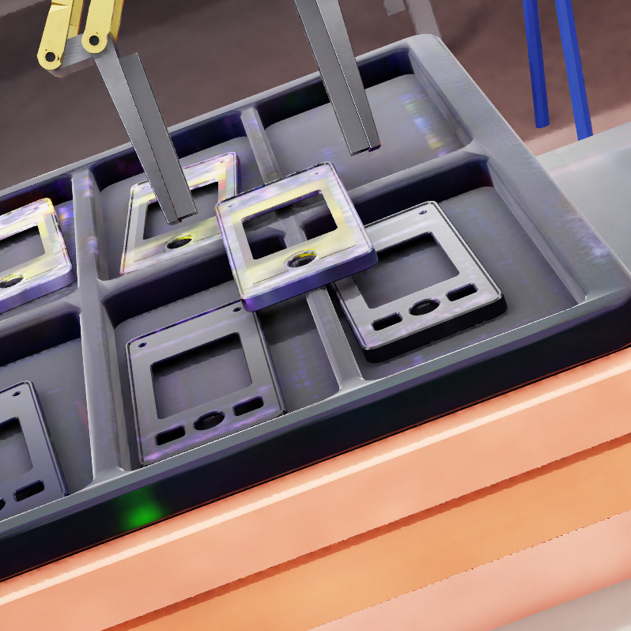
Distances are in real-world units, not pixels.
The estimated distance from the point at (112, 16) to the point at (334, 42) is 8.8 cm.
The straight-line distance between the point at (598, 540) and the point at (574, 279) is 8.6 cm.
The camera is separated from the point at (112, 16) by 72.2 cm.
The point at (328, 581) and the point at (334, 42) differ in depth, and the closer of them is the point at (328, 581).
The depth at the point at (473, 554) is 60.3 cm.
